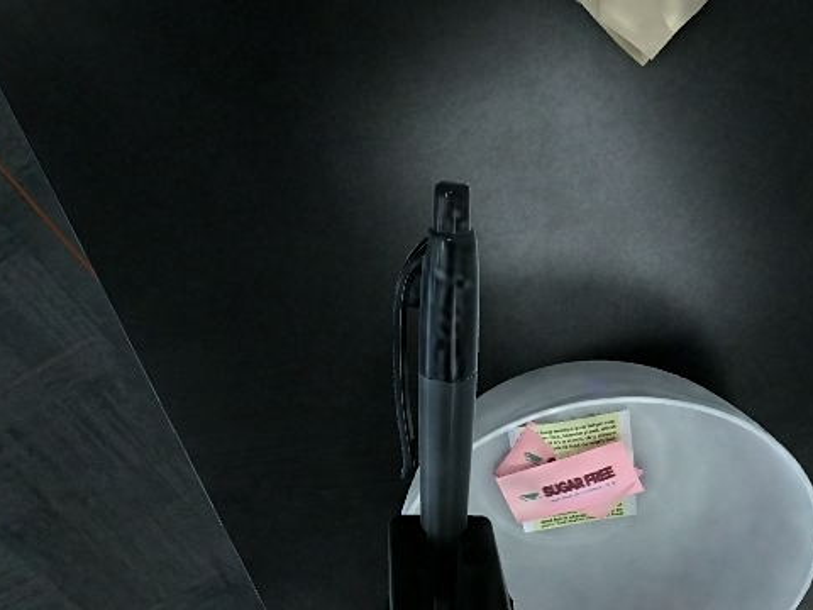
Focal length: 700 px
left or right of the jaws: the pink sweetener packet at 539,453
[1] right
[2] left

1

Tell me the sideways offset of the yellow paper packet at 576,443 relative to the end effector.
[1] 8 cm to the right
[2] 8 cm to the left

1

Tell me whether the brown paper at 644,26 sits left of the fingers.
[1] No
[2] Yes

1

In the gripper's own coordinates, how far up or down is the brown paper at 644,26 from its approach axis?
[1] 10 cm up
[2] 10 cm down

1

With 30 cm more along my pointing direction, would I still be short of the brown paper at 644,26?
[1] Yes
[2] No

2

How much farther forward along the approach axis is the yellow paper packet at 576,443 than the fingertips?
[1] 24 cm
[2] 36 cm
[3] 16 cm
[4] 11 cm

3

